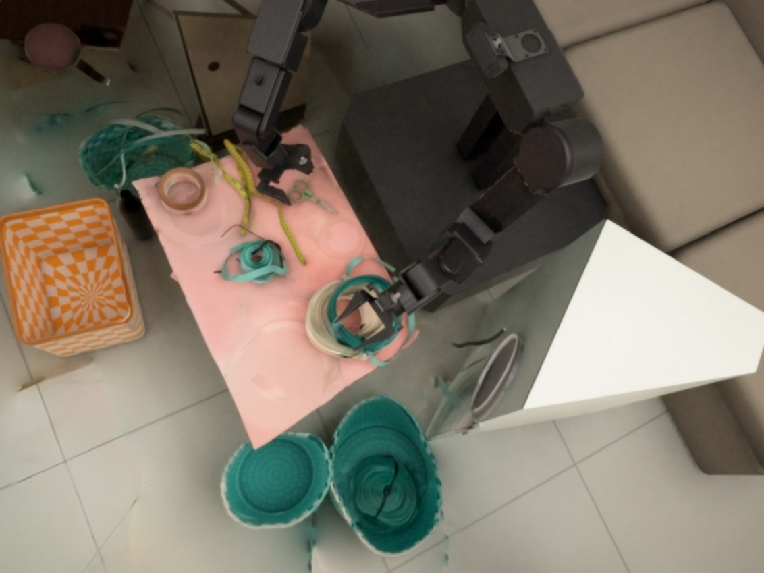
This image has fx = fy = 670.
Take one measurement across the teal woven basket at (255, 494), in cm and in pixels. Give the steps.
True size ≈ 24.3 cm
Edges: (220, 484), (331, 476)
Apparent size = √((331 - 220)² + (484 - 476)²) = 111 px
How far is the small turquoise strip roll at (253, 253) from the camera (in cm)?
152.0
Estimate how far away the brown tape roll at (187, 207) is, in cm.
153.5
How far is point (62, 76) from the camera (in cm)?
187.9
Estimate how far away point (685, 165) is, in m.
1.79
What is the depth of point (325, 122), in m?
2.03
